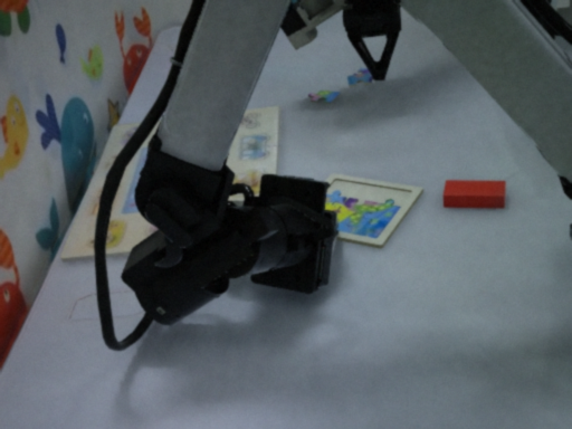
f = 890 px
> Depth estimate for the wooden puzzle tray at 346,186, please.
95.5 centimeters
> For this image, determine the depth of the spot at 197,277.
71.2 centimeters
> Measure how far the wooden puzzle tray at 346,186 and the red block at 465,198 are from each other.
13.4 centimeters
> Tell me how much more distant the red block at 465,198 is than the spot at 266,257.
18.1 centimeters
